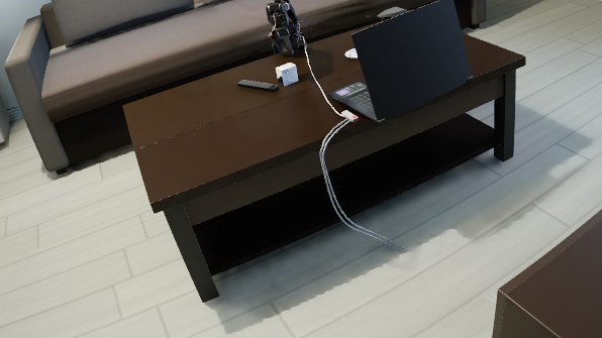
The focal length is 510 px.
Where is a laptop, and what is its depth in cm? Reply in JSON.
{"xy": [392, 67], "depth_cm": 131.4}
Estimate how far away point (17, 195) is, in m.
2.029
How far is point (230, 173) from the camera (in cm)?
123.6
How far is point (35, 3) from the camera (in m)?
2.700
